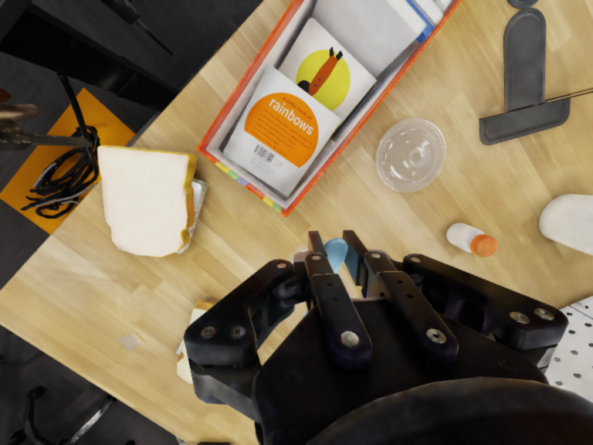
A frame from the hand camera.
- the clear lid at (x=398, y=157) z-depth: 12.1 inches
- measured depth of the orange circle book at (x=296, y=132): 10.1 inches
- proximity winner the black bookend at (x=539, y=114) vs pixel (x=314, y=111): Pixel (x=314, y=111)
